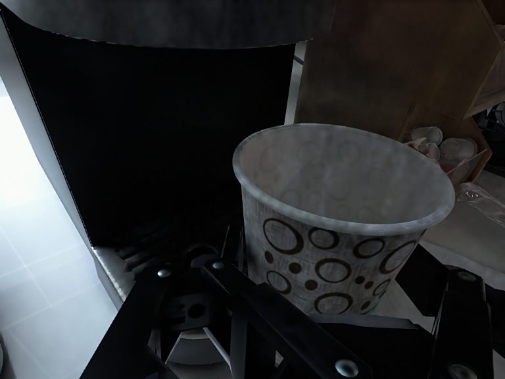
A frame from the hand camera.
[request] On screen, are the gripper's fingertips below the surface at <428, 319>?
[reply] No
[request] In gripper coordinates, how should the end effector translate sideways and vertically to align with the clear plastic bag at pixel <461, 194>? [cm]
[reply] Right: 20.4cm, then down: 3.0cm
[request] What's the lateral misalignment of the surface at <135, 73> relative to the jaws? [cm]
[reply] Left: 10.4cm
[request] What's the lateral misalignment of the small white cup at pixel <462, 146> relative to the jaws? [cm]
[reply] Right: 21.8cm
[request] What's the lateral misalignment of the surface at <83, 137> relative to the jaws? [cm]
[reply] Left: 13.5cm
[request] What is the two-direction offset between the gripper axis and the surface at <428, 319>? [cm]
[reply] Right: 10.5cm, then down: 9.2cm
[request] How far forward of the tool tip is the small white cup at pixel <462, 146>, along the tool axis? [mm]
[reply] 208mm
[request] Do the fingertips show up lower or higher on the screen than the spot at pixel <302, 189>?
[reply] Lower
